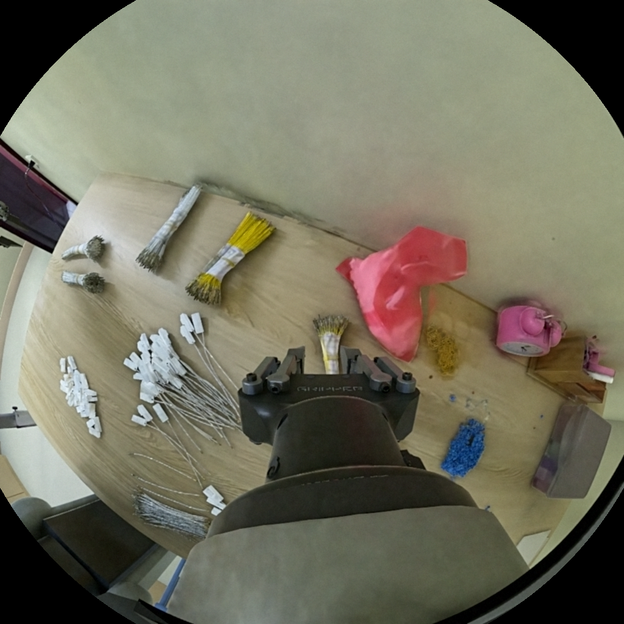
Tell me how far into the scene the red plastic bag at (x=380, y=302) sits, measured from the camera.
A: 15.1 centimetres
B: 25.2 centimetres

B

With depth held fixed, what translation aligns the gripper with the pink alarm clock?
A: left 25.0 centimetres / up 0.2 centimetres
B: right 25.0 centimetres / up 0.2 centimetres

B

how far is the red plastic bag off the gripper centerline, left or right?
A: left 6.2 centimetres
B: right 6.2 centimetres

B

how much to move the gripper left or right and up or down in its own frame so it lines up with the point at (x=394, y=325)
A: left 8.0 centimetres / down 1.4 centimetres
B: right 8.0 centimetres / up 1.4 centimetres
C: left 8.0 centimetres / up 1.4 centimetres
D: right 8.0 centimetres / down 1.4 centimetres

B

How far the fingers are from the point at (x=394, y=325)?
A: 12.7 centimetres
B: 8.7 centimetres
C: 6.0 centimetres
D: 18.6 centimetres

B

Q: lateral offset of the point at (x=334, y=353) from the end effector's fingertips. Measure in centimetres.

right 1.6 centimetres

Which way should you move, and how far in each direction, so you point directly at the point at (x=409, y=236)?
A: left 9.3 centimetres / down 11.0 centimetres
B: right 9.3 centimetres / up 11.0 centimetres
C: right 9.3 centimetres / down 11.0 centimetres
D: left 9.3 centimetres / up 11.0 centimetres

B

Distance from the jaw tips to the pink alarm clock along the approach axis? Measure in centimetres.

0.7 centimetres

